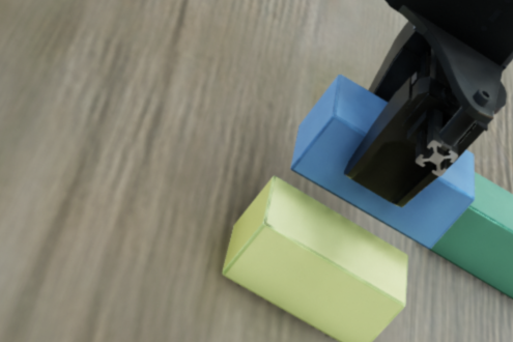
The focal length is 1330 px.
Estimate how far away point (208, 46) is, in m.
0.578
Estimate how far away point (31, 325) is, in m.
0.399
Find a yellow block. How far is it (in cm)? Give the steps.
Position in the image: (346, 294)
Edge pixels: (238, 219), (398, 313)
Size in pixels = √((398 − 238)² + (313 − 219)²) = 186 px
True size ≈ 6.7 cm
Distance from the camera = focal length × true size ÷ size in pixels = 1330 × 6.7 ÷ 186 = 47.9 cm
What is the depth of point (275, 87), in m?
0.585
